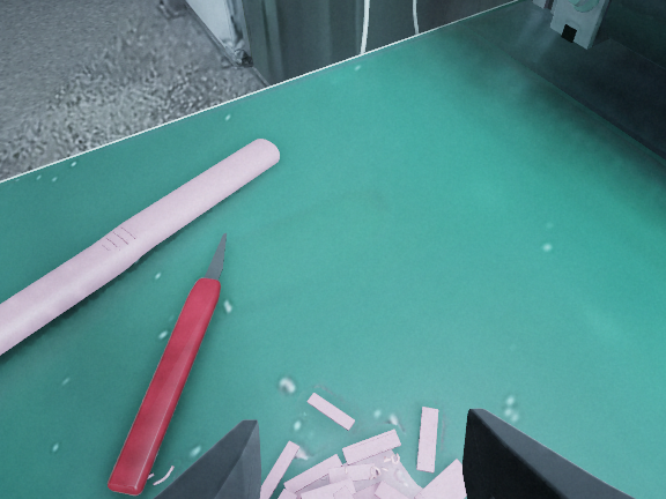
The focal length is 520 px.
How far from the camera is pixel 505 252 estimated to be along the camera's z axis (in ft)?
1.04

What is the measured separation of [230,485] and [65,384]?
0.25 meters

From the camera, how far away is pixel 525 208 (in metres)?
0.34

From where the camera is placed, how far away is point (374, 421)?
0.26 m

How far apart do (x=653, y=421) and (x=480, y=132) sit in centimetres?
22.6

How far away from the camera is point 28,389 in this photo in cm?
27.3

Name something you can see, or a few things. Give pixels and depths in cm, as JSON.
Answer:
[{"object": "red handled knife", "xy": [137, 476], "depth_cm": 23.6}]

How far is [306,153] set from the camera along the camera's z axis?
0.38 meters

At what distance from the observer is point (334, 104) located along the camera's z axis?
419 millimetres

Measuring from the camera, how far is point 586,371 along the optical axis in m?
0.27

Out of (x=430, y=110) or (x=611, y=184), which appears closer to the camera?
(x=611, y=184)

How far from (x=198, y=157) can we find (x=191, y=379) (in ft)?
0.58

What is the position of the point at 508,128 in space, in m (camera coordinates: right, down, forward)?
(0.133, -0.092, 0.391)

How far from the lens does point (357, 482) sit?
9.34 inches

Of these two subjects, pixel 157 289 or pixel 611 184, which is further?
pixel 611 184

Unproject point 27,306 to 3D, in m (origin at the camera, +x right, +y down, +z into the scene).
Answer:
(-0.167, 0.031, 0.282)

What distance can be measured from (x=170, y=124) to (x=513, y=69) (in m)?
0.29

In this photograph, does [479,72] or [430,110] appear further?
[479,72]
